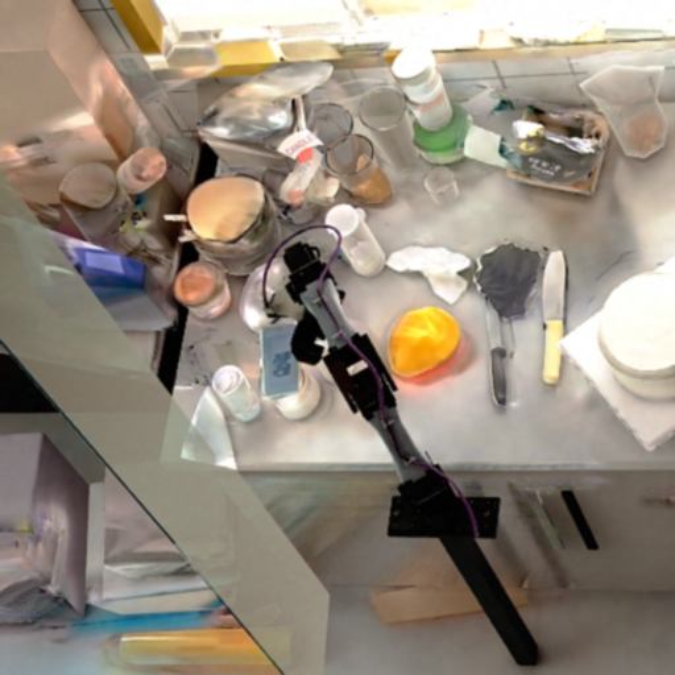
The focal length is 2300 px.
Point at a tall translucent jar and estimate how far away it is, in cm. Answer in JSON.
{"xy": [357, 243], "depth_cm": 454.3}
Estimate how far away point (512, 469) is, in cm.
438.3
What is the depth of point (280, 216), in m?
4.784
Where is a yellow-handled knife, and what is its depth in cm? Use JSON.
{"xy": [553, 317], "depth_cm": 446.8}
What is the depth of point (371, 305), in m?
4.613
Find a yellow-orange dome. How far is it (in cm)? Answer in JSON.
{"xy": [434, 331], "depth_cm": 447.3}
